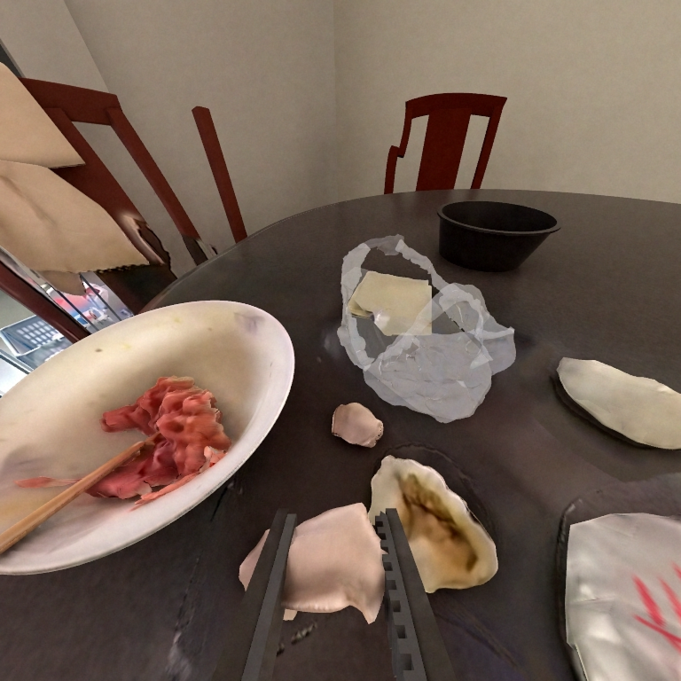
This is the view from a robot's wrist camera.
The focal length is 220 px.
Input: Say how far the surface at (616, 227) is from the red minced meat at (188, 429). I need it in cm. Round it.
Output: 83 centimetres
Input: distance from camera to the black round container at (461, 228)? I need it in cm. Round it.
Output: That's 32 centimetres.
Input: Is the gap between the camera and the red minced meat at (188, 429) smaller than 5.7 centimetres? Yes or no?
Output: No
Input: I want to know how far the dumpling at (334, 575) is from the camera. I need it in cm. Round it.
Output: 6 centimetres, roughly.
Input: Estimate the distance from the camera to the beige cloth at (30, 198). I need it in cm. Round it.
Output: Maybe 41 centimetres.
Input: Can you tell how far the surface at (658, 166) is from the camera? I need it in cm. Round it.
Output: Maybe 103 centimetres.
